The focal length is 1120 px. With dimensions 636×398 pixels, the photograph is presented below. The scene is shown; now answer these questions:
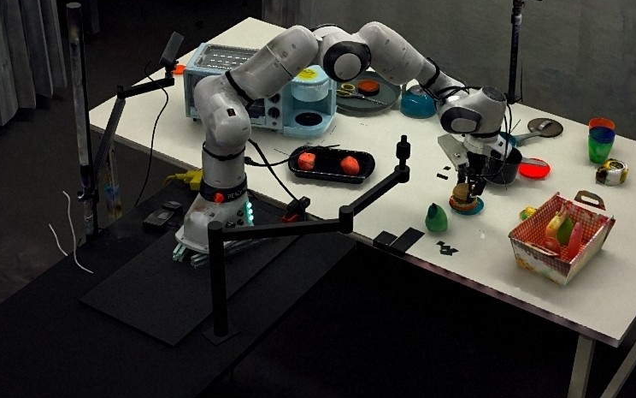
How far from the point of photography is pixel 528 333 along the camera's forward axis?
3895mm

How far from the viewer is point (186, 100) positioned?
349.3 centimetres

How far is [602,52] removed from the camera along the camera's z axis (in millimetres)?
3744

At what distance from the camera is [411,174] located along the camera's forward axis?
3.329m

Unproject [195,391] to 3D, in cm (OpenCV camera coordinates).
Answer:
(-28.0, 43.9, 255.2)

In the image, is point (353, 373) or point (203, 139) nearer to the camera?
point (203, 139)

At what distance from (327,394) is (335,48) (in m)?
1.360

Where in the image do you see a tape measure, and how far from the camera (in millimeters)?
[611,173], 3266 millimeters

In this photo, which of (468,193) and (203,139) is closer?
(468,193)

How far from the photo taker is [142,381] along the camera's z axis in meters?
2.577

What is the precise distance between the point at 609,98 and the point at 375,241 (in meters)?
1.219

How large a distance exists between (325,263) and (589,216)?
2.396 feet

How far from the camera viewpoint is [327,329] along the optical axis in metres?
3.904

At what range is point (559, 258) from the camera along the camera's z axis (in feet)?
9.594

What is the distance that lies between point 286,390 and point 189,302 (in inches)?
37.96

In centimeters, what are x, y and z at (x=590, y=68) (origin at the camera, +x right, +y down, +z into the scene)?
(92.8, -44.6, 379.7)

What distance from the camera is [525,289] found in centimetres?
289.1

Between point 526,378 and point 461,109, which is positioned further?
point 526,378
